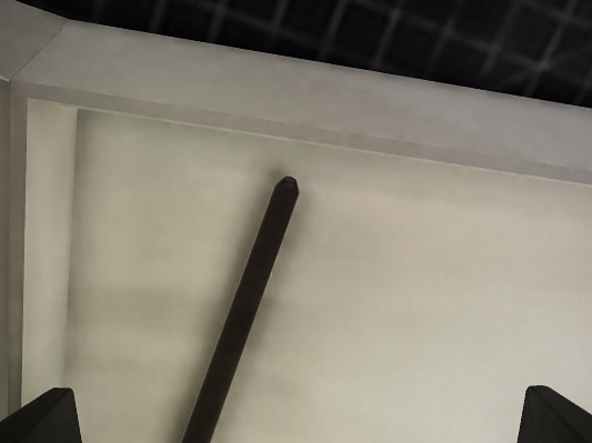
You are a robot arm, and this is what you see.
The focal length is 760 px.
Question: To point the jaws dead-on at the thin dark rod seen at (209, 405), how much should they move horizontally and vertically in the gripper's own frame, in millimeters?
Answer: left 20 millimeters; down 32 millimeters

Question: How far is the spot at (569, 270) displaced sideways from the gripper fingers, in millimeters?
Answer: right 57 millimeters

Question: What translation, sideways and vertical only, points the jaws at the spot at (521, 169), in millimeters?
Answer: right 33 millimeters; up 33 millimeters

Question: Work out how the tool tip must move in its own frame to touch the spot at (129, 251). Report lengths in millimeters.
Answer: left 35 millimeters; up 3 millimeters; forward 48 millimeters

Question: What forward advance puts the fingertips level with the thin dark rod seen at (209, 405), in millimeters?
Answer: 41 millimeters

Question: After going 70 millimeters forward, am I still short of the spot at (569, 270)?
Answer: no

